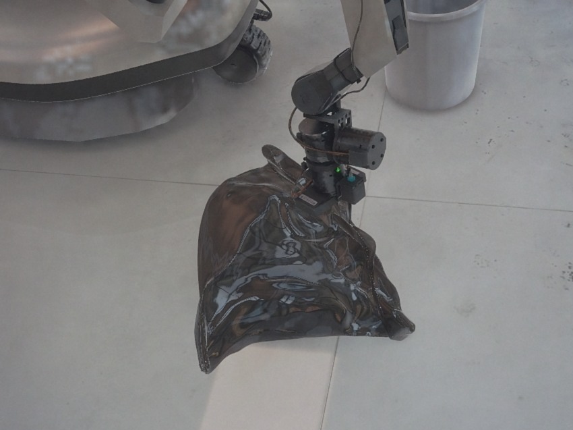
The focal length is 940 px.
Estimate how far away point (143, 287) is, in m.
1.63
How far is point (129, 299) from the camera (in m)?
1.61
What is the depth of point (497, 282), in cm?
159.9
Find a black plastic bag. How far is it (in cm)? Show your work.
Location: (263, 274)
Edge pixels: (272, 145), (305, 337)
Size in pixels = √((305 − 272)² + (337 − 145)²) = 195 px
Real size ≈ 32.2 cm
Depth = focal length × real size / size in pixels = 940 × 32.2 / 195 = 155.2 cm
